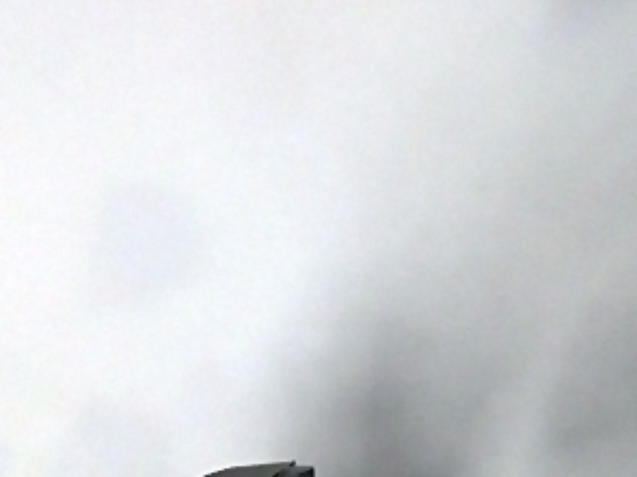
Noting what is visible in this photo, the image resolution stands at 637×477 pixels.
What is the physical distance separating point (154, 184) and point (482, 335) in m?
0.058

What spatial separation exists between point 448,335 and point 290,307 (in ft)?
0.085

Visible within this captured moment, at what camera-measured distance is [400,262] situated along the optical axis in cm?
20.4

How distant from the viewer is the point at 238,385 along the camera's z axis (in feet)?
0.692

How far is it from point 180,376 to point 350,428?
2.9 cm

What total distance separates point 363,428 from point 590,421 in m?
0.037

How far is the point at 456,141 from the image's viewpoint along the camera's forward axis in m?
0.198

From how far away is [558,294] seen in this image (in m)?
0.204

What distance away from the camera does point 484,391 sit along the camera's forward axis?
8.21 inches

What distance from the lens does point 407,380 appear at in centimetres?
20.9

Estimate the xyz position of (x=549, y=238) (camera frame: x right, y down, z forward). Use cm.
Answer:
(3.7, 0.0, 20.1)

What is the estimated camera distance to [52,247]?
0.679 feet

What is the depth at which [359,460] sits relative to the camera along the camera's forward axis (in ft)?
0.699

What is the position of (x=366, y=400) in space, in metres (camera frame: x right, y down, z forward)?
(0.008, 0.027, 0.210)

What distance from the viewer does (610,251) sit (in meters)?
0.201

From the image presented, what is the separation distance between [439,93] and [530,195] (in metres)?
0.022

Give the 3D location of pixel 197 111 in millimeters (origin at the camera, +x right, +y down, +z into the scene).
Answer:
(-19, -20, 200)
